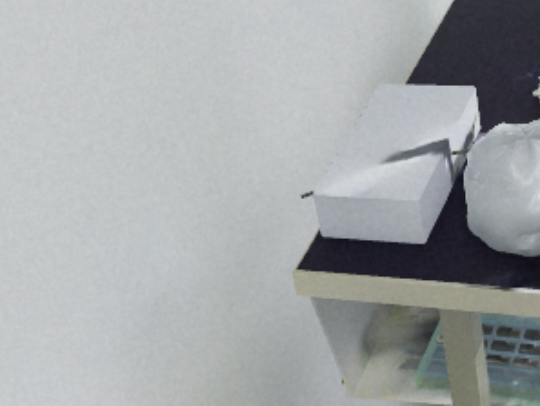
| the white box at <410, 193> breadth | 0.14 meters |
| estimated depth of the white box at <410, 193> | 1.59 meters |
